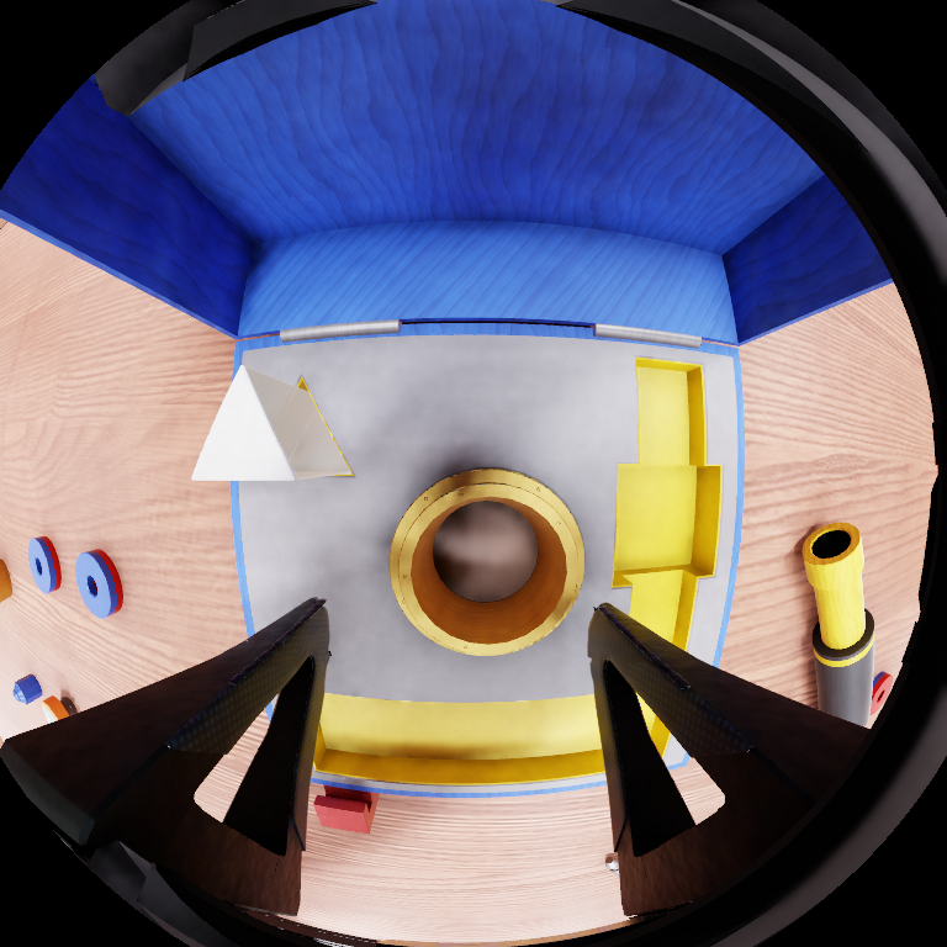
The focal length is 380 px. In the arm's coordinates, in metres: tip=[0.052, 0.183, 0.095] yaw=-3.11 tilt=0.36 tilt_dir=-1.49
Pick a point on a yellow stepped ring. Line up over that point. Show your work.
Yellow stepped ring: pixel (508, 594)
Going straight down, the gripper lands at: (461, 578)
Error right in the picture ≈ 0.017 m
Error up in the picture ≈ -0.006 m
Picture right, in the arm's axes = (cos(yaw), sin(yaw)) = (cos(-3.11), sin(-3.11)) = (-1.000, -0.032)
Picture up, in the arm's axes = (-sin(yaw), cos(yaw)) = (0.032, -1.000)
Move = error right × picture right + error up × picture up = 0.017 × (-1.000, -0.032) + (-0.006) × (0.032, -1.000) = (-0.017, 0.005) m
Goal = tip + move = (0.052, 0.183) + (-0.017, 0.005) = (0.035, 0.188) m
Distance to move = √((-0.017)² + 0.005²) = 0.018 m
Lined up before moving (within 0.02 m)? 0.018 < 0.02, so yes
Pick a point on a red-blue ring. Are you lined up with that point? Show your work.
Red-blue ring: pixel (101, 577)
Going straight down, the gripper lands at: (461, 578)
Error right in the picture ≈ -0.190 m
Error up in the picture ≈ -0.021 m
Picture right, in the arm's axes = (cos(yaw), sin(yaw)) = (cos(-3.11), sin(-3.11)) = (-1.000, -0.032)
Picture up, in the arm's axes = (-sin(yaw), cos(yaw)) = (0.032, -1.000)
Move = error right × picture right + error up × picture up = -0.190 × (-1.000, -0.032) + (-0.021) × (0.032, -1.000) = (0.189, 0.027) m
Goal = tip + move = (0.052, 0.183) + (0.189, 0.027) = (0.241, 0.210) m
Distance to move = √(0.189² + 0.027²) = 0.191 m
Lined up (within 0.02 m)? 0.191 ≥ 0.02, so no
